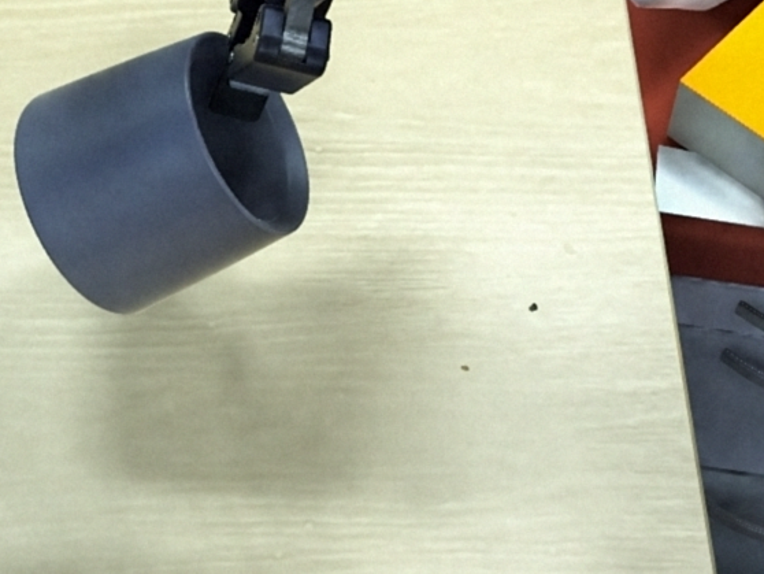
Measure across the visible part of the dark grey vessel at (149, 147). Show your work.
True size ≈ 9.1 cm
Edge pixels: (109, 67), (213, 275)
Apparent size = √((213 − 109)² + (275 − 67)²) = 233 px
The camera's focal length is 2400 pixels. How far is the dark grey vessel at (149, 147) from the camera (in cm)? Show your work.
Distance = focal length × true size ÷ apparent size = 2400 × 9.1 ÷ 233 = 93.7 cm
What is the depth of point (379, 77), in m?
1.107
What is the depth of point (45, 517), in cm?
95.4
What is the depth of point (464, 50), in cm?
112.1
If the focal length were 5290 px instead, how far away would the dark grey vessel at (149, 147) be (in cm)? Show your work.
Distance = focal length × true size ÷ apparent size = 5290 × 9.1 ÷ 233 = 206.6 cm
